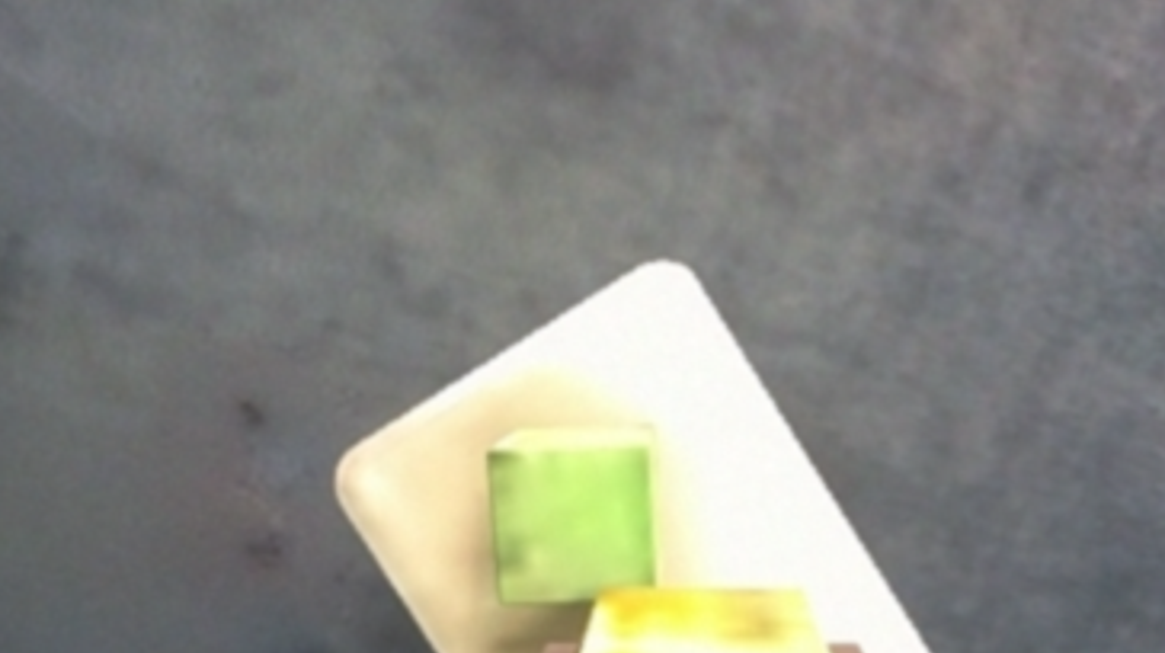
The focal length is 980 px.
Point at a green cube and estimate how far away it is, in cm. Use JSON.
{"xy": [555, 536], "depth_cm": 21.3}
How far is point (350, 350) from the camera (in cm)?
35.9
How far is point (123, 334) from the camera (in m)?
0.353
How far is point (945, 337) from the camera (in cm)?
37.1
